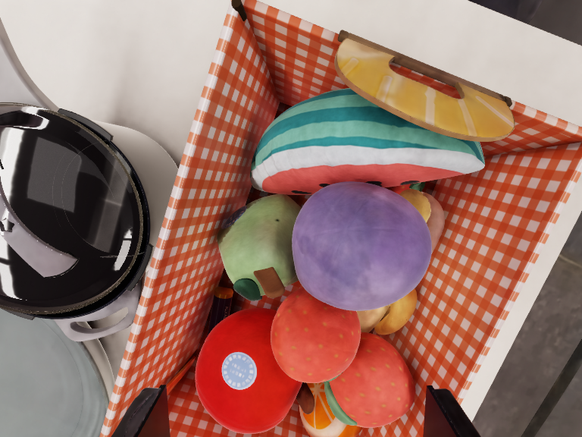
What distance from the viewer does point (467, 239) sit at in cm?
20.4

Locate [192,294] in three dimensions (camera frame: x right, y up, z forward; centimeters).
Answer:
(-6.4, -5.0, 21.9)

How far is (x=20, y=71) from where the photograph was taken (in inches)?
6.77

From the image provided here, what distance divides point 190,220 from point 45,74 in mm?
174

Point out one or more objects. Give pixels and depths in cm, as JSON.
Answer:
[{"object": "red tomato", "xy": [258, 383], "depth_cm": 19.3}, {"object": "purple round toy", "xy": [339, 268], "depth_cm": 14.3}, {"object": "red round toy fruit", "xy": [301, 335], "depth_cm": 16.8}]

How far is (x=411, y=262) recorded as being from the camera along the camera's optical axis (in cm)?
14.4

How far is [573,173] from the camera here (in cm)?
15.6

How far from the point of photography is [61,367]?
27.7 centimetres

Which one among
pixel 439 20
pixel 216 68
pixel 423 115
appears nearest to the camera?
pixel 423 115

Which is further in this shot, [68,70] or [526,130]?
[68,70]

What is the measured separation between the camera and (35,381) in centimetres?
28.0

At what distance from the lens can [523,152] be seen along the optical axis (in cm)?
18.5

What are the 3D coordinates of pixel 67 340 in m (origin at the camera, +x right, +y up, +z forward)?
(-0.181, -0.099, 0.272)

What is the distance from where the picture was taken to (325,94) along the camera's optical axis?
0.170m

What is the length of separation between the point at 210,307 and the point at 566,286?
126.0 centimetres

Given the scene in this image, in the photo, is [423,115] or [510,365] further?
[510,365]

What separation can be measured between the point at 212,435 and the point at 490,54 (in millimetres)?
327

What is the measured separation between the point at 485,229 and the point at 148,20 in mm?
259
